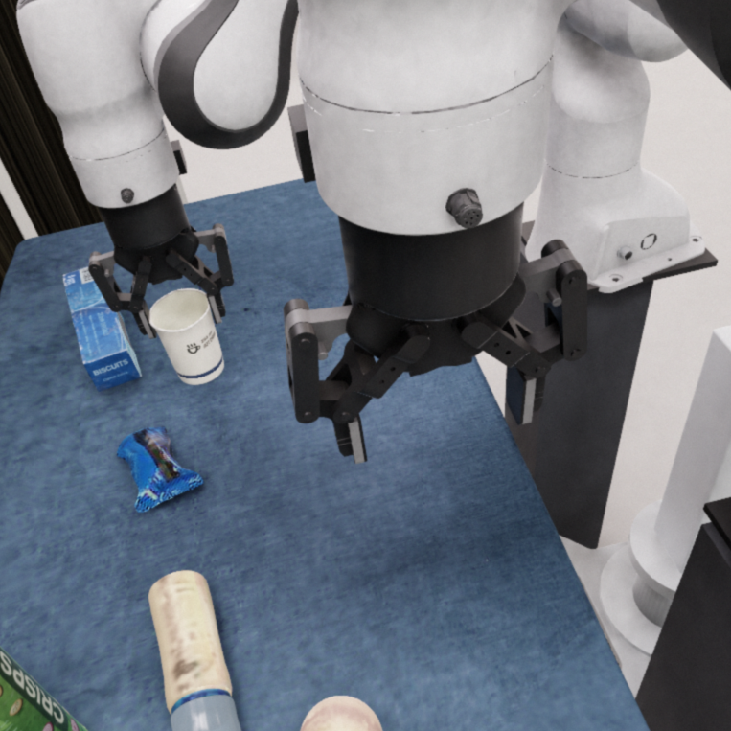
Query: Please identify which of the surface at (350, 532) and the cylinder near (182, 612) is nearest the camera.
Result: The cylinder near (182, 612)
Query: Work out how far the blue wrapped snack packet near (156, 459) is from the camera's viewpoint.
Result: ~0.780 m
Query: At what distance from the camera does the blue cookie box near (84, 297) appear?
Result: ~0.969 m
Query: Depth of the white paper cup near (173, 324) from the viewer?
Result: ~0.816 m
